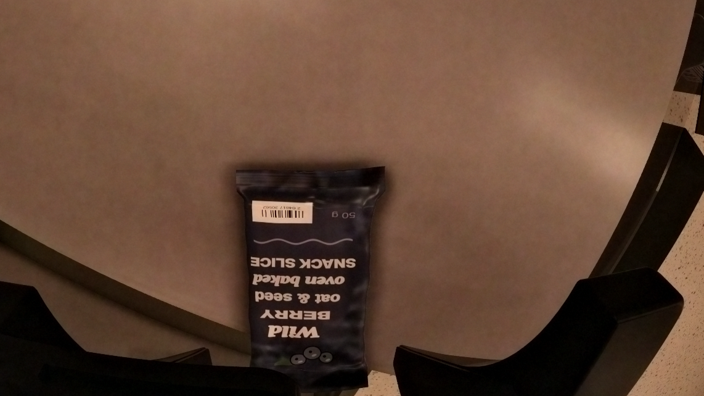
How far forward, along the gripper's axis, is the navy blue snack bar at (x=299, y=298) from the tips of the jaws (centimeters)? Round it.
The approach depth from the fingertips to the navy blue snack bar at (x=299, y=298) is about 4 cm.
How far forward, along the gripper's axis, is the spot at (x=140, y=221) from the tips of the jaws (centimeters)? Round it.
The approach depth from the fingertips to the spot at (x=140, y=221) is about 6 cm.
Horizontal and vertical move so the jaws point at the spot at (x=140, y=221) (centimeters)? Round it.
The end effector points straight at the spot at (x=140, y=221) after shifting 8 cm left and 2 cm up.
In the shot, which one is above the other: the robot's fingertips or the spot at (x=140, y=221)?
The spot at (x=140, y=221) appears above the robot's fingertips in the shot.
